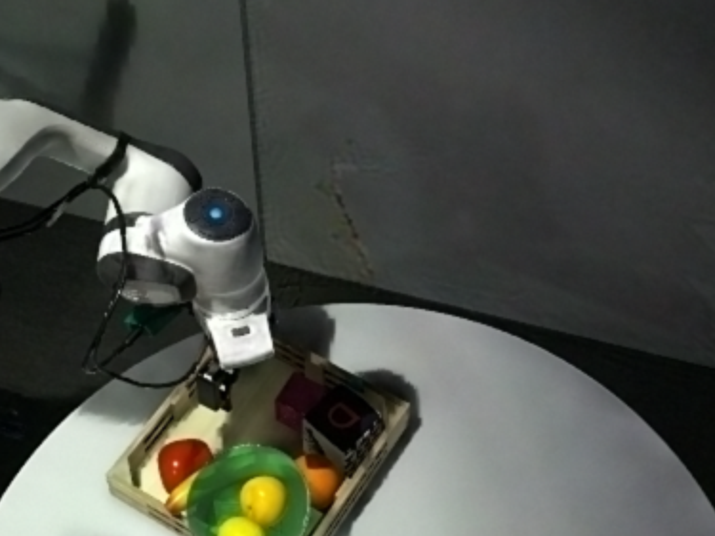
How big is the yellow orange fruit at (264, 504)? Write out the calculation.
True span ≈ 5.9 cm
Edges: (264, 477), (264, 526)
Span in pixels = 526 - 477 = 49 px
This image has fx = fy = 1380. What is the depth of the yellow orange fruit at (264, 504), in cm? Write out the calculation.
Distance from the camera = focal length · true span / span in pixels = 1380 · 5.9 / 49 = 166.2 cm
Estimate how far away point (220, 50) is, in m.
2.496
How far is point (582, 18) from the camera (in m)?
2.191
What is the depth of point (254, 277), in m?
1.500
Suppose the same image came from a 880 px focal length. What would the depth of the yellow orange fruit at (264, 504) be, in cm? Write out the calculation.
Distance from the camera = focal length · true span / span in pixels = 880 · 5.9 / 49 = 106.0 cm
